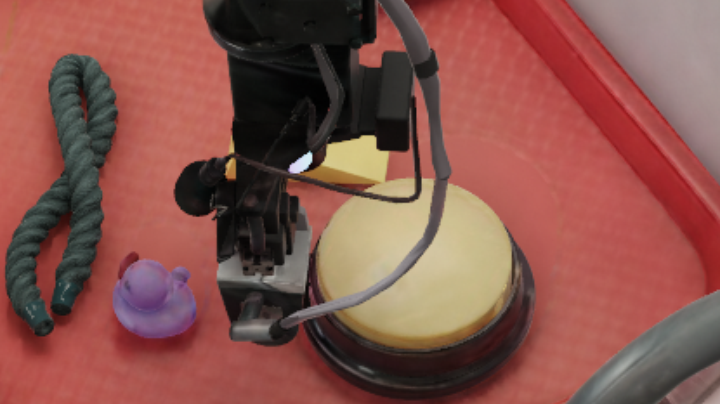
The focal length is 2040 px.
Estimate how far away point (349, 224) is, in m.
0.76
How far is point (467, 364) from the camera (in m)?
0.74
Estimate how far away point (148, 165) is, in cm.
83.5
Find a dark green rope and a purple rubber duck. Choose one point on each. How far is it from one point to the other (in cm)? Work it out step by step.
Dark green rope: at (73, 271), depth ≈ 79.1 cm
Purple rubber duck: at (160, 292), depth ≈ 75.9 cm
Difference in the image plane ≈ 3.4 cm
Depth difference = 79.1 - 75.9 = 3.2 cm
Total distance = sqrt(difference in the image plane^2 + depth difference^2) = sqrt(3.4^2 + 3.2^2) = 4.7 cm
